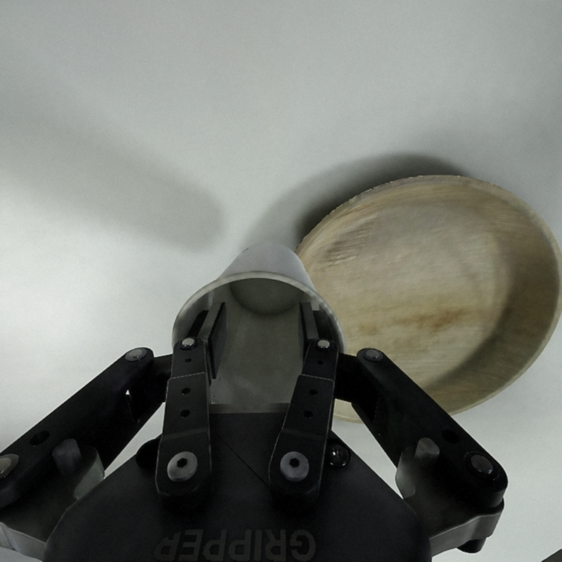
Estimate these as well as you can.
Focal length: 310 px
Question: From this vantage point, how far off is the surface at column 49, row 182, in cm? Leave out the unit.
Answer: 24.1

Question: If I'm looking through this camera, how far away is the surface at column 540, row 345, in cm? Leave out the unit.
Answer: 27.7

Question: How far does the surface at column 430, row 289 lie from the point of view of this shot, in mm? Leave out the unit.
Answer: 286

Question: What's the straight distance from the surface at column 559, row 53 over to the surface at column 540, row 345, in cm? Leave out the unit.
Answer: 22.8

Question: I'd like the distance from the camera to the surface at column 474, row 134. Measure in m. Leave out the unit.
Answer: 0.237

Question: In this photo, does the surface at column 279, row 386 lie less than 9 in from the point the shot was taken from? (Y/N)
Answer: Y

